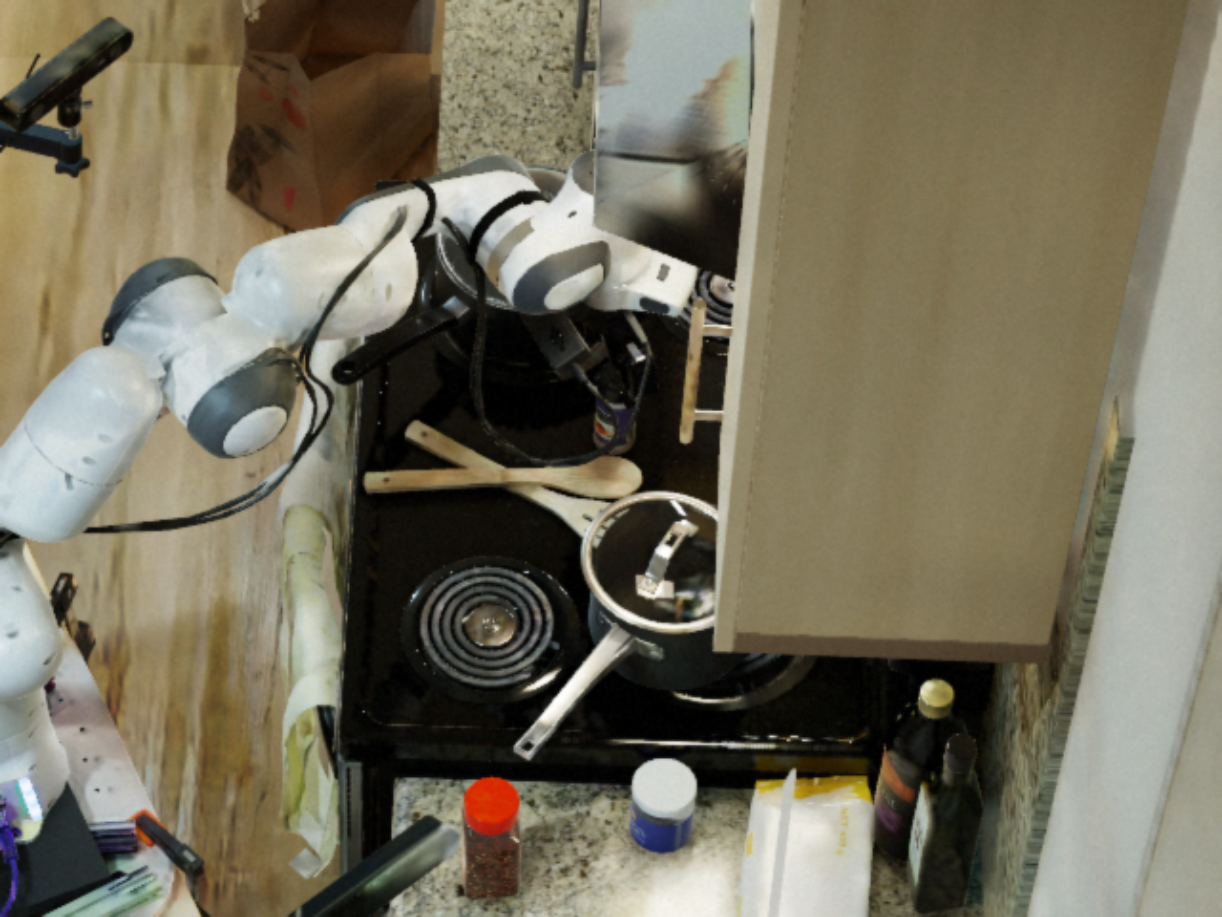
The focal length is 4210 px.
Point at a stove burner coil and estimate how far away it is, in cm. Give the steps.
Location: (489, 633)
Opposite edges: (424, 643), (551, 611)
Apparent size = √((551 − 424)² + (643 − 611)²) = 131 px
Actual size ≈ 13.9 cm
Depth = focal length × actual size / apparent size = 4210 × 13.9 / 131 = 446.7 cm
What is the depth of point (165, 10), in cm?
616.8
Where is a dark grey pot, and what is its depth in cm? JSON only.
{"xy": [652, 652], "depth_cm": 430.2}
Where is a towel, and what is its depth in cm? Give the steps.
Location: (312, 639)
Opposite edges: (309, 506), (309, 878)
Apparent size = 878 − 506 = 372 px
Actual size ≈ 42.5 cm
Depth = focal length × actual size / apparent size = 4210 × 42.5 / 372 = 481.0 cm
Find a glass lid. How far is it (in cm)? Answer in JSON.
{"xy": [632, 553], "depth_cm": 431.8}
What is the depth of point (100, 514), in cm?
561.5
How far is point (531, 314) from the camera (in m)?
4.238
